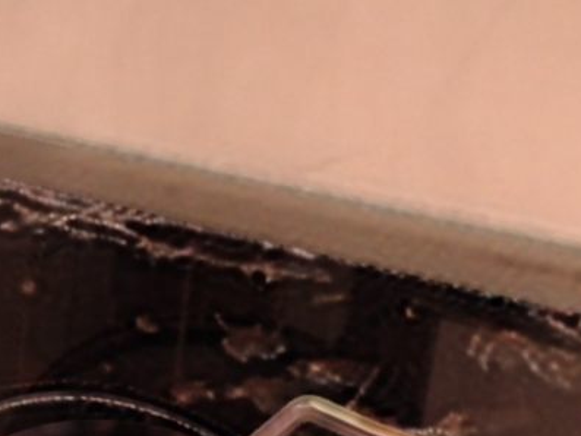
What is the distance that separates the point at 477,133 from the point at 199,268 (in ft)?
0.14

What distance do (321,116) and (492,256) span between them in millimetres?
31

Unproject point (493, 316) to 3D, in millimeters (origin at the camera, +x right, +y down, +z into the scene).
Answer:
(27, 13, 146)

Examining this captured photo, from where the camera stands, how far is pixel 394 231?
148 mm

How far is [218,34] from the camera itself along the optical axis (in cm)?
15.5

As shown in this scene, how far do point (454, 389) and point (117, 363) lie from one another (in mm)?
51

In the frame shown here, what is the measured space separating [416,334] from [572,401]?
23mm

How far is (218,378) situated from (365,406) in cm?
2.2

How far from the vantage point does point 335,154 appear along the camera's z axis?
6.02 inches

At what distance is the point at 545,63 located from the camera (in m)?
0.14

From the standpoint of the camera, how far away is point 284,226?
0.501ft

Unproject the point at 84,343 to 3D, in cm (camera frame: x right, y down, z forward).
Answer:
(-3.1, 1.9, 16.7)

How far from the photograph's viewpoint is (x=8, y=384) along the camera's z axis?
0.17 metres

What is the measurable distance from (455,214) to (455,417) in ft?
0.09

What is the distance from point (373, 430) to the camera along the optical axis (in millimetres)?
127

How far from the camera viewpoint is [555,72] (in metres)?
0.14

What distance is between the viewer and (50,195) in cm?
16.4

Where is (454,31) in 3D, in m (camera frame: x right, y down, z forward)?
(0.021, -0.024, 0.144)
